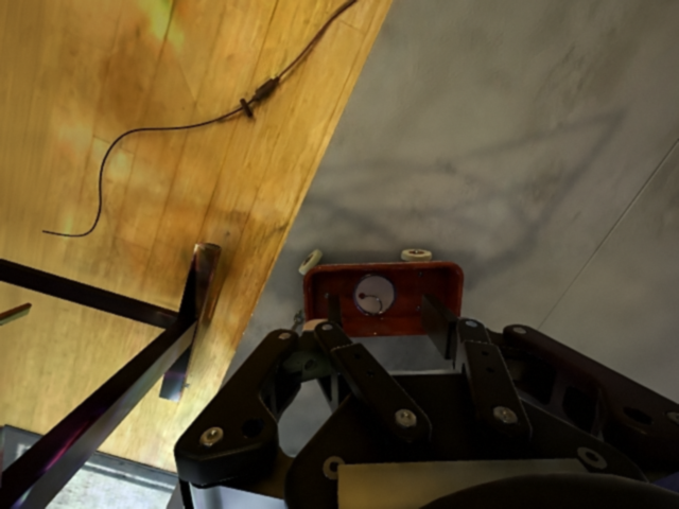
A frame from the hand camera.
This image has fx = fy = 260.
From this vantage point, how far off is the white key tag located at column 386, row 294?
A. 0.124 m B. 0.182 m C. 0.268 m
B
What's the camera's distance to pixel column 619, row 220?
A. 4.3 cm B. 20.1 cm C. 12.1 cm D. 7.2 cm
B
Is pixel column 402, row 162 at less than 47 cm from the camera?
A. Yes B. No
A
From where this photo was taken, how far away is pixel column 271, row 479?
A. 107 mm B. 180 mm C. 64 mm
C
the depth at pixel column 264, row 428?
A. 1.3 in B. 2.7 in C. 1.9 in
B
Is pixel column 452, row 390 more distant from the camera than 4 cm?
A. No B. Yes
B
